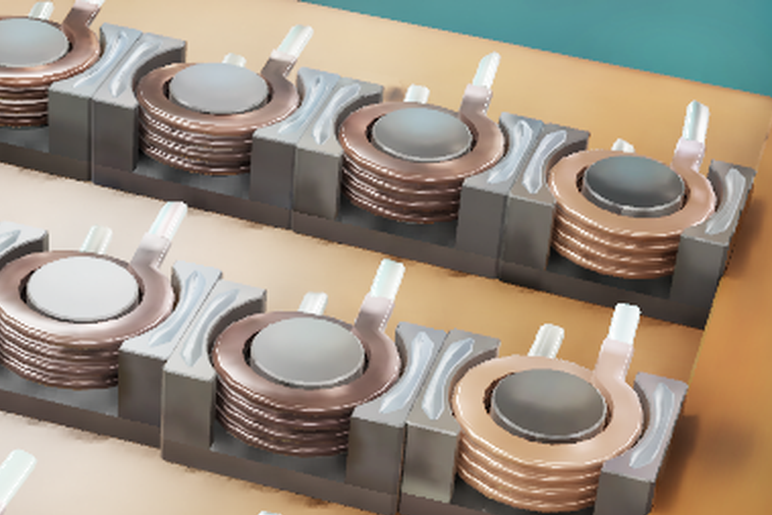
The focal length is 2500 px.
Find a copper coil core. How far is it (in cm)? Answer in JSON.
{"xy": [553, 473], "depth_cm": 31.8}
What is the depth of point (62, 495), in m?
0.33
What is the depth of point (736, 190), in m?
0.37
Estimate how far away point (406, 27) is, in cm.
43.2
